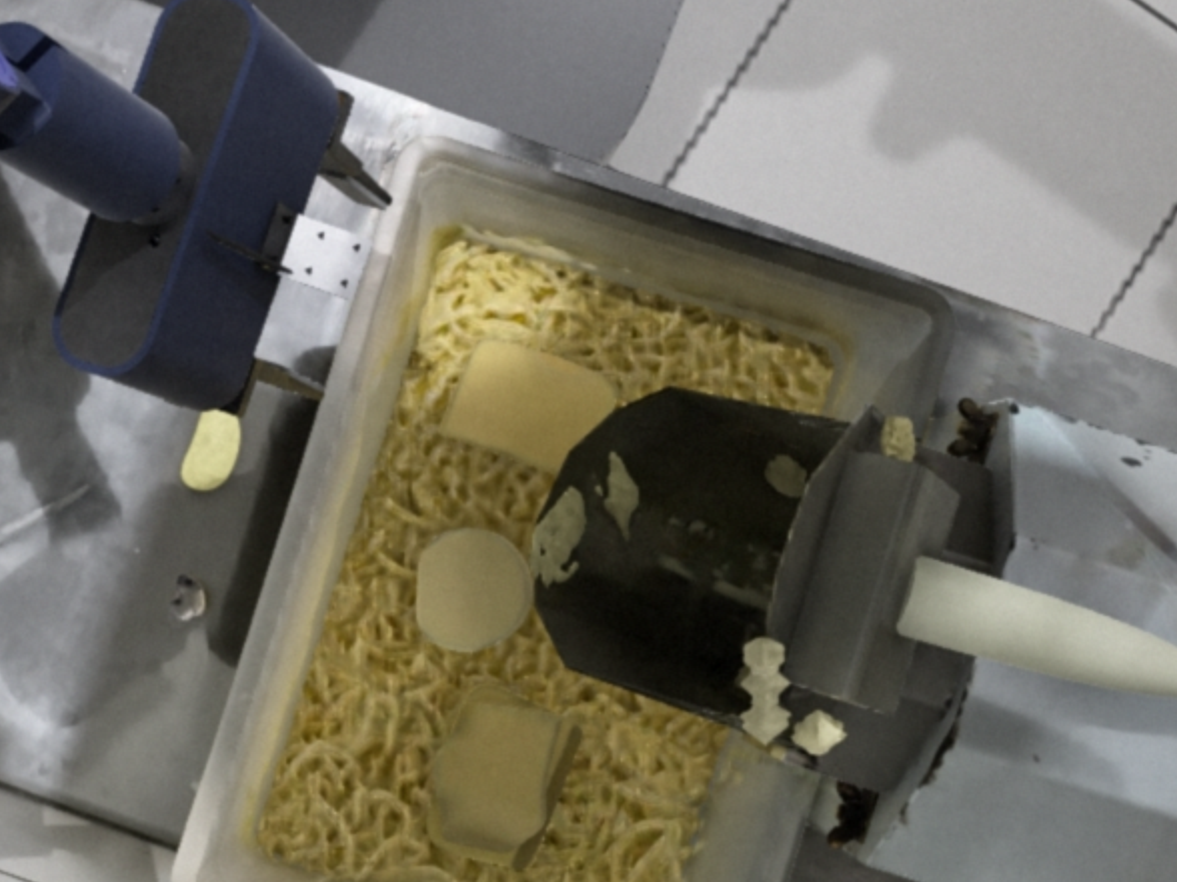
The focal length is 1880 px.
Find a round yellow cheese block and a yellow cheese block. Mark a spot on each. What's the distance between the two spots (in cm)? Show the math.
Round yellow cheese block: at (493, 577), depth ~ 109.8 cm
Yellow cheese block: at (527, 399), depth ~ 111.7 cm
Difference in the image plane ~ 10.7 cm
Depth difference = 111.7 - 109.8 = 1.9 cm
Straight-line distance = sqrt(difference in the image plane**2 + depth difference**2) = sqrt(10.7**2 + 1.9**2) = 10.9 cm
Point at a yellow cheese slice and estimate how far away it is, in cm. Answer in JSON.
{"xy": [211, 465], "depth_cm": 118.8}
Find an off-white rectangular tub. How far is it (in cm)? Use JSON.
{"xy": [643, 239], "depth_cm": 104.9}
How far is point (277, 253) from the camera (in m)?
0.793
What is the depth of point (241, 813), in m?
1.066
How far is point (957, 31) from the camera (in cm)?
206.0
